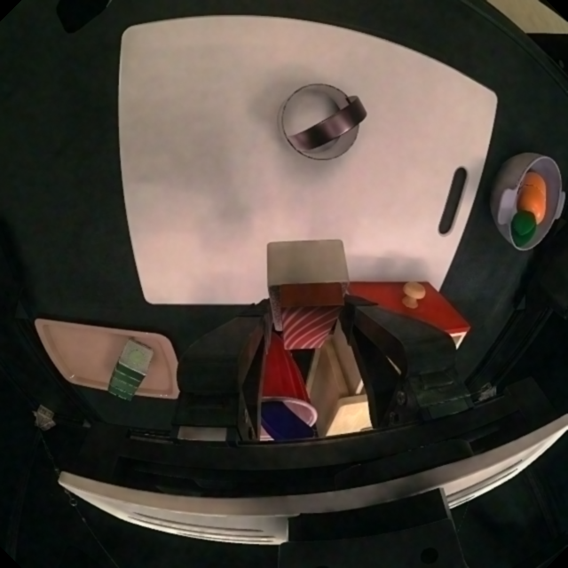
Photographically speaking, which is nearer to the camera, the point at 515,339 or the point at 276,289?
the point at 276,289

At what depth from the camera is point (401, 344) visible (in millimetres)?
76

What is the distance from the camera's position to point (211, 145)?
0.614 feet

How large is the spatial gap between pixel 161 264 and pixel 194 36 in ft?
0.683

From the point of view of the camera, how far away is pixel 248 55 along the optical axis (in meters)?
0.148

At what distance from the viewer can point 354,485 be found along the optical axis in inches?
1.69

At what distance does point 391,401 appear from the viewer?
8.4 centimetres

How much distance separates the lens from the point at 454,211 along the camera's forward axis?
252mm

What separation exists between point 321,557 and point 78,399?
560 mm

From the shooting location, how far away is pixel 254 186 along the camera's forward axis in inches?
8.36

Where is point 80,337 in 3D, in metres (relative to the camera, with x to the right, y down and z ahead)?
(-0.279, 0.073, 0.285)

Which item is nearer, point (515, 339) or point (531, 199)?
point (531, 199)

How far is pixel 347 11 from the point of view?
131 mm

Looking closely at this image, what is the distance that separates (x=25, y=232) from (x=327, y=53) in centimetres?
35.1

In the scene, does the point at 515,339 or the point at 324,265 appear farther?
the point at 515,339

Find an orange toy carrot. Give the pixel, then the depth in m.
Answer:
(521, 222), 0.185 m

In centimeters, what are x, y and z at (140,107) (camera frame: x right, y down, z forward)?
(-11.4, -14.0, 15.8)

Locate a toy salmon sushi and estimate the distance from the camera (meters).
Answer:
(306,302), 0.101 meters

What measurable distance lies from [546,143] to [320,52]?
1.094ft

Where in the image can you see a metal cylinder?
(327, 133)
